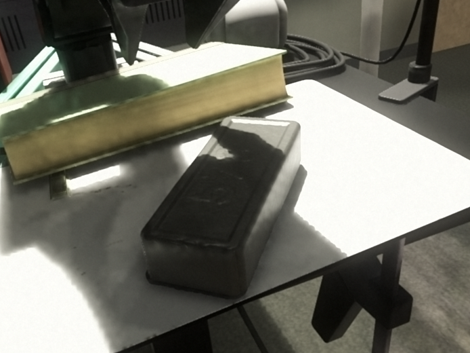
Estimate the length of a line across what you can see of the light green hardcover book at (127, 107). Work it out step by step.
True span ≈ 20.9 cm
Endpoints: (3, 144), (282, 63)
Span in the image = √((282 − 3)² + (144 − 63)²) = 291 px
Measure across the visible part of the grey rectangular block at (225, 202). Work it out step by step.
True span ≈ 5.4 cm
Endpoints: (176, 182), (274, 223)
Span in the image = √((274 − 176)² + (223 − 182)²) = 106 px
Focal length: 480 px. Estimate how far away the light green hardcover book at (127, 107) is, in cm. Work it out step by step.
Distance from the camera = focal length × true span ÷ span in the image = 480 × 20.9 ÷ 291 = 34.5 cm
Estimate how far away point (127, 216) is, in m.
0.279
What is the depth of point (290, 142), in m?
0.269
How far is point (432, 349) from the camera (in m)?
1.359
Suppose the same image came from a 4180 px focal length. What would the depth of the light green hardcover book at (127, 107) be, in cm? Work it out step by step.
Distance from the camera = focal length × true span ÷ span in the image = 4180 × 20.9 ÷ 291 = 300.2 cm
